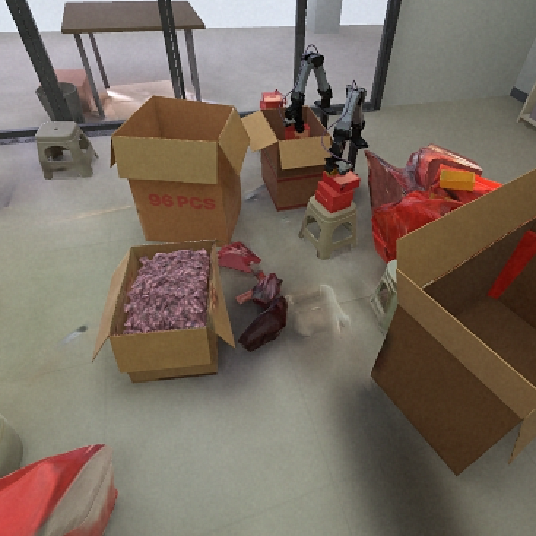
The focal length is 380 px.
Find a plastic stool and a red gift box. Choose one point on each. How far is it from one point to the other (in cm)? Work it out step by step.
Plastic stool: pixel (59, 133), depth ≈ 251.8 cm
Red gift box: pixel (349, 184), depth ≈ 204.8 cm
Difference across the image ≈ 194.9 cm
Depth difference = 251.8 − 204.8 = 47.0 cm
Straight-line distance = √(difference across the image² + depth difference²) = √(194.9² + 47.0²) = 200.5 cm
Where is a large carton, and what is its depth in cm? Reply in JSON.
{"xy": [453, 368], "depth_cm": 123.9}
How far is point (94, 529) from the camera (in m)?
1.171
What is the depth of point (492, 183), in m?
2.065
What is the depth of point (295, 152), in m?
2.233
